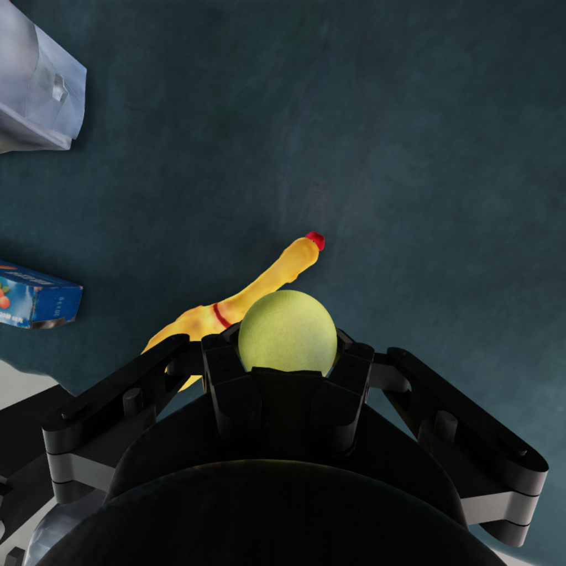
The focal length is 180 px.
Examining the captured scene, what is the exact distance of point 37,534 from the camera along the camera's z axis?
237mm

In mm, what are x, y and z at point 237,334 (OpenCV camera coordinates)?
(-29, 33, 115)

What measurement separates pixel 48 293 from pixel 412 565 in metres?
0.349

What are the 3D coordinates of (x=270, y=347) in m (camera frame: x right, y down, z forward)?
(-0.007, 0.034, 0.094)

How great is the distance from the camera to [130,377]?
0.224 ft

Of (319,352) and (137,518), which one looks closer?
(137,518)

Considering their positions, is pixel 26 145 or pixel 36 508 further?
pixel 36 508

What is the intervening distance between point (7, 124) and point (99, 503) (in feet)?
1.681

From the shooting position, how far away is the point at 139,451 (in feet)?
0.146

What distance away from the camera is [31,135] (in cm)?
21.2

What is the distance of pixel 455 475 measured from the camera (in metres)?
0.048

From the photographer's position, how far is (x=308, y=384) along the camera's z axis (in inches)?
2.77

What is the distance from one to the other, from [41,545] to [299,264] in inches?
19.24

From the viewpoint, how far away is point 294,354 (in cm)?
9.3

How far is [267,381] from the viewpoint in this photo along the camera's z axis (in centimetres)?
7.1

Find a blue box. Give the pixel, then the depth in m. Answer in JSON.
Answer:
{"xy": [45, 296], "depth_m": 0.210}

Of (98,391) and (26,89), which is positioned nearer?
(98,391)

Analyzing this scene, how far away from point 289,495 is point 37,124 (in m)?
0.400
